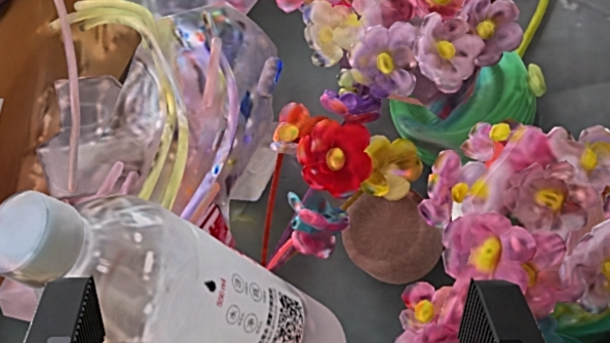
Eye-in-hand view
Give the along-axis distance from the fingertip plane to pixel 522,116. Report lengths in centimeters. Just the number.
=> 21.0
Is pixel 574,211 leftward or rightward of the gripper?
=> right
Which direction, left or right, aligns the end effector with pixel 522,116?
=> right
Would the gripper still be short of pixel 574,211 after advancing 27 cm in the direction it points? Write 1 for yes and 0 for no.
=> 0
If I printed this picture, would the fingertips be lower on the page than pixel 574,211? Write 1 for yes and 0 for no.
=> 1
